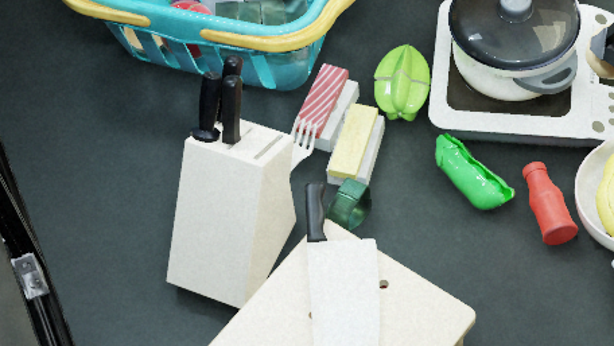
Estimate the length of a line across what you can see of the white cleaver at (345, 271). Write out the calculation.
True size ≈ 5.4 cm
Endpoints: (308, 274), (378, 270)
Size in pixels = sqrt((378 - 308)^2 + (274 - 270)^2) = 70 px
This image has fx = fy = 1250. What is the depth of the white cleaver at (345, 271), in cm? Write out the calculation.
Depth = focal length * true size / size in pixels = 1250 * 5.4 / 70 = 96.4 cm
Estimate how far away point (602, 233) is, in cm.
106.9
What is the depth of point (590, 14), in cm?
118.4
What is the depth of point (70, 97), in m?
1.205
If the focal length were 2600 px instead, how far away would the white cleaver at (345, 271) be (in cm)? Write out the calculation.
Depth = focal length * true size / size in pixels = 2600 * 5.4 / 70 = 200.6 cm
